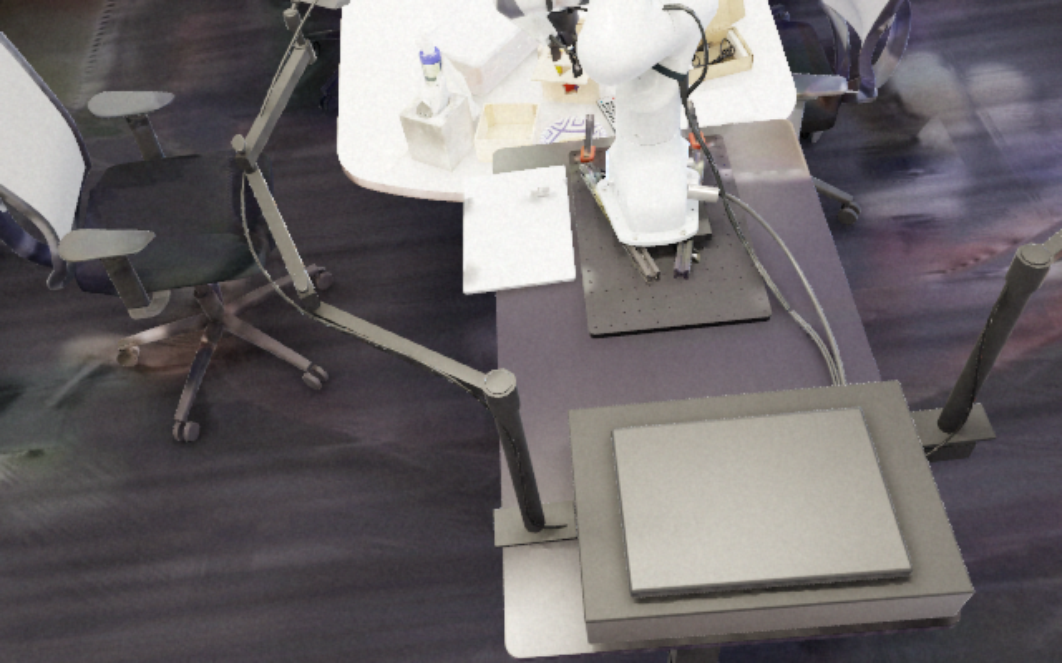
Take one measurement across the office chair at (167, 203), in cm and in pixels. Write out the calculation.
Real span ≈ 56.0 cm
Edge pixels: (76, 283), (230, 149)
Span in the image = √((230 − 76)² + (283 − 149)²) = 204 px
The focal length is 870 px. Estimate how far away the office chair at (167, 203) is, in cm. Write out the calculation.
Depth = focal length × real span / span in the image = 870 × 56.0 / 204 = 238.8 cm
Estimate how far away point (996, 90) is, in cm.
302.6
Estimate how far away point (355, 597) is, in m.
2.173
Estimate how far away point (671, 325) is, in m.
1.448
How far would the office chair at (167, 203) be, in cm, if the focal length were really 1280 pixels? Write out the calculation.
Depth = focal length × real span / span in the image = 1280 × 56.0 / 204 = 351.4 cm
